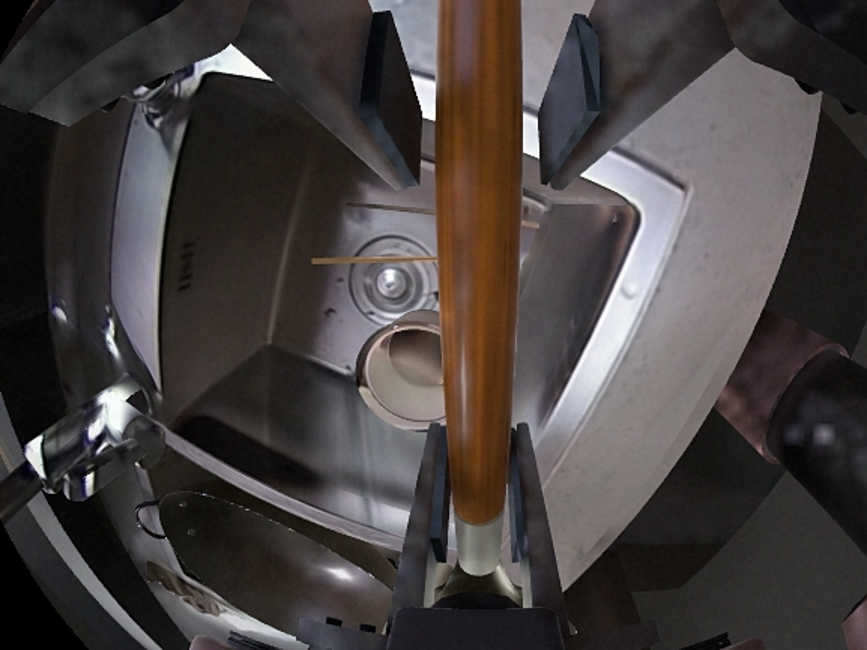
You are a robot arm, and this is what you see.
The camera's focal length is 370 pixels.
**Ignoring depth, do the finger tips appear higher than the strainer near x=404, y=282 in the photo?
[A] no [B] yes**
A

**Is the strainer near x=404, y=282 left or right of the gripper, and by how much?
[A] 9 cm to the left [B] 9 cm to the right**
A

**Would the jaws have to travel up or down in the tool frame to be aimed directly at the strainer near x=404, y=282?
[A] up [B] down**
B

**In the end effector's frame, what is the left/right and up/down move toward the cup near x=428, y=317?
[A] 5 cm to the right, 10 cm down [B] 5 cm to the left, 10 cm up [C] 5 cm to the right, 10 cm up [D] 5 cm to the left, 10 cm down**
D

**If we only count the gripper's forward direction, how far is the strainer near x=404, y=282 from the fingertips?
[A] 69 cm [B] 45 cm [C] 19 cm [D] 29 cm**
D

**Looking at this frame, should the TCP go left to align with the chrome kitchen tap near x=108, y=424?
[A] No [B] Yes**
B

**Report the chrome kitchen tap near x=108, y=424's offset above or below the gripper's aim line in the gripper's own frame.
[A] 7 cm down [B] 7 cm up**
A

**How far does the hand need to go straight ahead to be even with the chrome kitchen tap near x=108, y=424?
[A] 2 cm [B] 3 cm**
A

